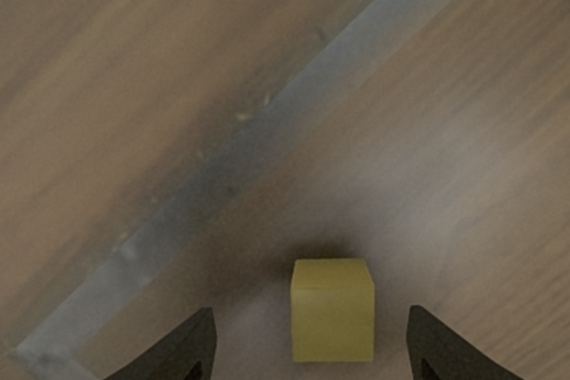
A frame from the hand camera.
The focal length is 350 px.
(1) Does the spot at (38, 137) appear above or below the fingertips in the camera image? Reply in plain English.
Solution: In the camera image, the spot at (38, 137) is above the fingertips.
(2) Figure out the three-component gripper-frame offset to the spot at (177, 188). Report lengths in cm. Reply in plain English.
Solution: Shift 5.0 centimeters to the left, 2.9 centimeters up and 3.8 centimeters forward.
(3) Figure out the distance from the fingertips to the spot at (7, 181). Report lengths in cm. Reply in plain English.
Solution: Roughly 12.4 centimeters.
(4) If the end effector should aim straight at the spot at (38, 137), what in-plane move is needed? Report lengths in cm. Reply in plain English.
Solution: The move is 9.9 centimeters to the left and 4.6 centimeters up.
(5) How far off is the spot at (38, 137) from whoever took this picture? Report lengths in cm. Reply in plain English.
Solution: The spot at (38, 137) sits about 12.6 centimeters away.
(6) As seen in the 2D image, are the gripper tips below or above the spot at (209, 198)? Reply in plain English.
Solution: In the 2D image, the gripper tips are below the spot at (209, 198).
